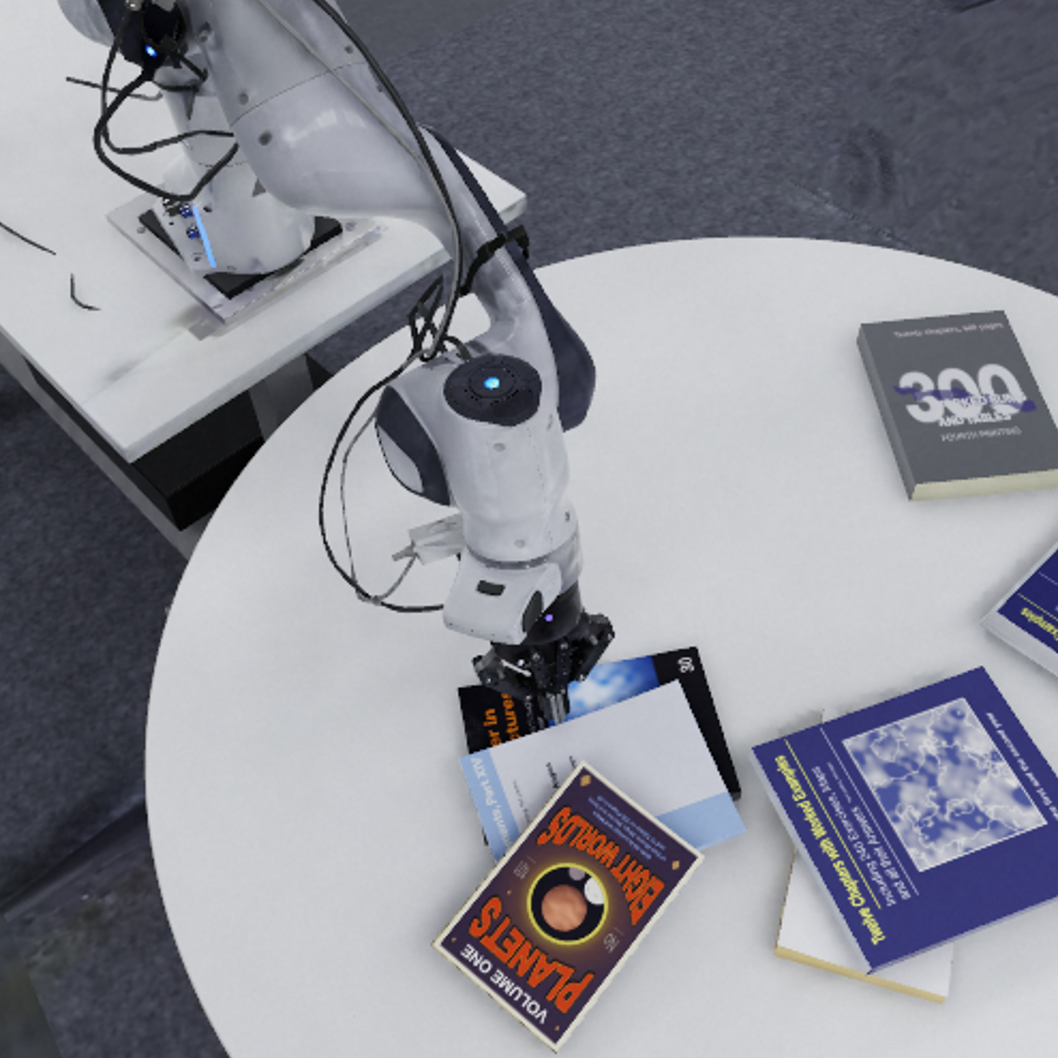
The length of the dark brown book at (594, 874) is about 19.7 centimetres.
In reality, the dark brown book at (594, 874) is 12.9 centimetres wide.
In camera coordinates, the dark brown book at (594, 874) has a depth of 100.2 centimetres.
